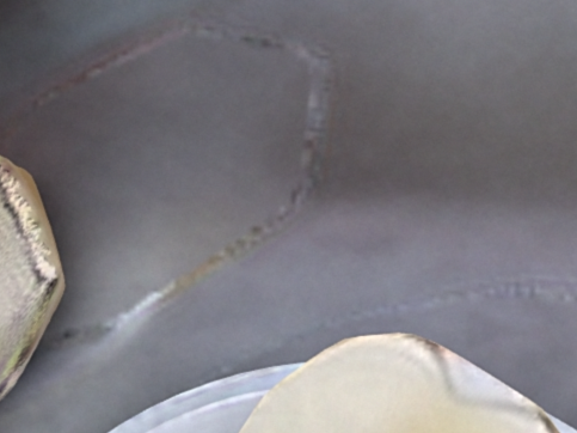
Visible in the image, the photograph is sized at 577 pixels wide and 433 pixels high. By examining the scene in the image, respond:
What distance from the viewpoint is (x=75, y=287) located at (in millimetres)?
295

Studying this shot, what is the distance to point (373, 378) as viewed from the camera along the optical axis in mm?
195

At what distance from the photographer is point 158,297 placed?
293mm

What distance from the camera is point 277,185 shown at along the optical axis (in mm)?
301

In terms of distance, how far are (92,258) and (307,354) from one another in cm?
5.8

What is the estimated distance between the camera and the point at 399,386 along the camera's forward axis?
0.634 ft

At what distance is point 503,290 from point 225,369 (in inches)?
2.72

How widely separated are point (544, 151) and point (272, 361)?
86 mm

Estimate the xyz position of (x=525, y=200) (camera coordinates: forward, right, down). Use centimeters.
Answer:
(29.5, 5.9, -0.4)

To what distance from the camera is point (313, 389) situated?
0.644 feet

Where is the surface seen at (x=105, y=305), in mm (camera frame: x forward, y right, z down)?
(293, -44, 21)

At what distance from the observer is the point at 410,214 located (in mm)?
296

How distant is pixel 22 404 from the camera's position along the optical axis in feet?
0.938

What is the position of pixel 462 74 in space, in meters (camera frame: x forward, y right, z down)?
(0.309, 0.046, -0.037)

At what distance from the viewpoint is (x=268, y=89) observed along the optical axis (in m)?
0.311

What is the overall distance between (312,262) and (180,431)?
66 millimetres
